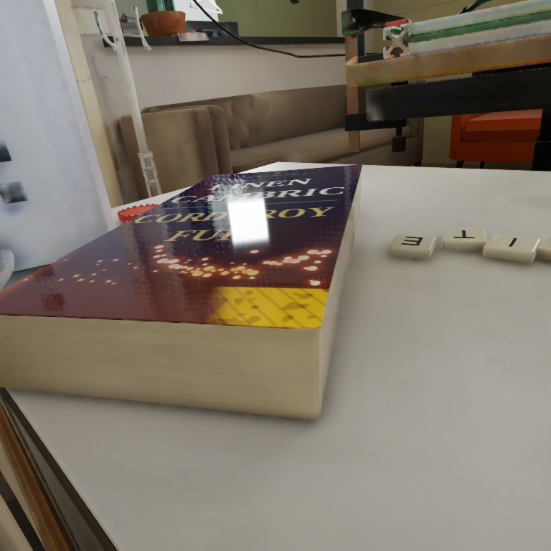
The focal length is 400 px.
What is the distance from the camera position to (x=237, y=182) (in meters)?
0.244

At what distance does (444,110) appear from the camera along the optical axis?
1.788ft

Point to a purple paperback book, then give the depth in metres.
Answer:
(281, 250), 0.130 metres

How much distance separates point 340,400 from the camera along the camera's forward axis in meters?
0.105

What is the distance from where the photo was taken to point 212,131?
1.716 meters

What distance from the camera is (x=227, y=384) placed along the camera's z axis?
10.1cm

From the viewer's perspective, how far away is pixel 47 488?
305 millimetres

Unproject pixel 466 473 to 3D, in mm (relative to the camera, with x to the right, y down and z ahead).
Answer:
(40, 41, 82)

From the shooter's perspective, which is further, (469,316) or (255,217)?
(255,217)

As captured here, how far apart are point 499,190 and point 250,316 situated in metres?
0.245

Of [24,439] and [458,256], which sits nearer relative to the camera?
[458,256]

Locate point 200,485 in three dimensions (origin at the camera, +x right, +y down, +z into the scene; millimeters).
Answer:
(-16, 46, 86)

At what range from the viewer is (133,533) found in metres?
0.078

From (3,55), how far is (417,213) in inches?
8.64

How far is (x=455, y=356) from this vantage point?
0.381 ft

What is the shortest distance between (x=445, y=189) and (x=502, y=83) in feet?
1.065

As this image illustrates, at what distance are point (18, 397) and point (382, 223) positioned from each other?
0.192 m

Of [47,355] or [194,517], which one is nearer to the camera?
[194,517]
